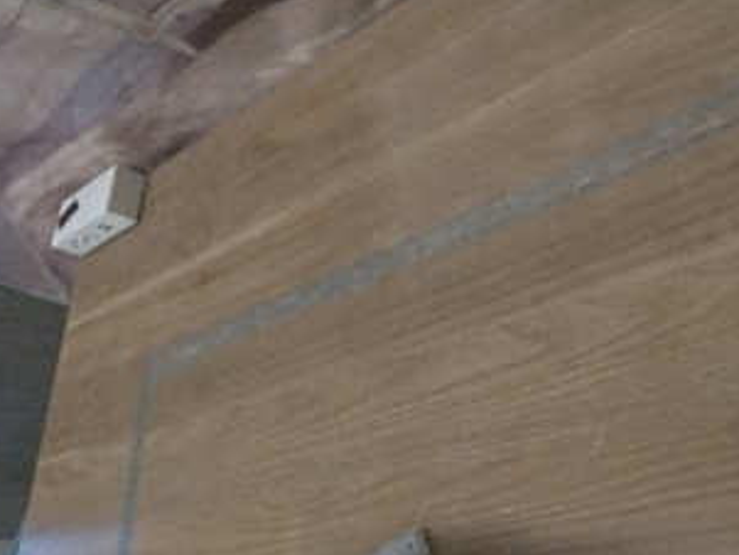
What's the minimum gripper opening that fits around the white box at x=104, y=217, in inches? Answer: 3.3 in
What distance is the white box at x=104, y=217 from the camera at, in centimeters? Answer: 79.2 cm
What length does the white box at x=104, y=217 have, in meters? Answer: 0.157 m
